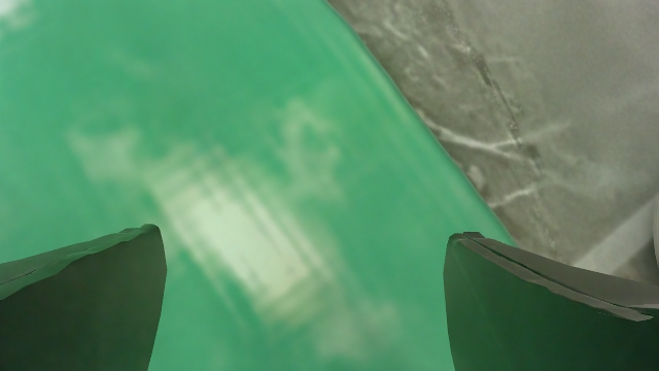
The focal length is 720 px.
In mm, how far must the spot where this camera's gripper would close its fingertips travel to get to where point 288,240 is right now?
125

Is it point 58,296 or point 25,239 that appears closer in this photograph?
point 58,296

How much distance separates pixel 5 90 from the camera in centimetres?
23.6

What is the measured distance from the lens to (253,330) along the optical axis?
24.3cm

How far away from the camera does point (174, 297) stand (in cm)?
23.9

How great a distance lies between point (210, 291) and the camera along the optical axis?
24.2 centimetres

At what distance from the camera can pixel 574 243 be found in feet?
0.920

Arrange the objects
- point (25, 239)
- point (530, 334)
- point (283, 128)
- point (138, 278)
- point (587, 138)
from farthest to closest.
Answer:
point (587, 138)
point (283, 128)
point (25, 239)
point (138, 278)
point (530, 334)

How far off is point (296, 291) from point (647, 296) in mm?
185

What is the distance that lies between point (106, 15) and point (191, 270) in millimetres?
91

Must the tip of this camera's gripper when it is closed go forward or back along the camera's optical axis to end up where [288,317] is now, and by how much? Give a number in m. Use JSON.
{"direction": "forward", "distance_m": 0.120}

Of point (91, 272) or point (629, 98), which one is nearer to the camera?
point (91, 272)

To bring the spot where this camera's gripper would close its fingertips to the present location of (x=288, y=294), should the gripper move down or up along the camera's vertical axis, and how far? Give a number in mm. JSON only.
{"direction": "down", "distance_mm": 32}

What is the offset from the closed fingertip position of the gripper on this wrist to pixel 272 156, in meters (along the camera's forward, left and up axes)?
(0.126, 0.015, 0.016)

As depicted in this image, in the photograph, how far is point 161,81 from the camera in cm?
24.7

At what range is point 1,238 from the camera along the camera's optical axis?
0.230 meters

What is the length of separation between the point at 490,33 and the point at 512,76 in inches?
0.75

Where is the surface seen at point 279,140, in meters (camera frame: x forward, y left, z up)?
(0.253, 0.017, 0.016)

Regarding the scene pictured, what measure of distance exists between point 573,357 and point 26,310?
0.179ft

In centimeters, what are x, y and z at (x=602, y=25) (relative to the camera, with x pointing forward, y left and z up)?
(29.6, -11.2, 6.5)

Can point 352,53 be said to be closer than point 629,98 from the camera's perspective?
Yes

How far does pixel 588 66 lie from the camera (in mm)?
292

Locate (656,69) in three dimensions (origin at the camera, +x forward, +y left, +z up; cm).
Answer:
(29.8, -13.5, 4.8)

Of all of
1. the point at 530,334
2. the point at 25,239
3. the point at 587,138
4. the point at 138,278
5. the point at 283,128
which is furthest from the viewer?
the point at 587,138

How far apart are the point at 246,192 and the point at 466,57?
0.102m

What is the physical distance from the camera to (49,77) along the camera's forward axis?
0.785 ft
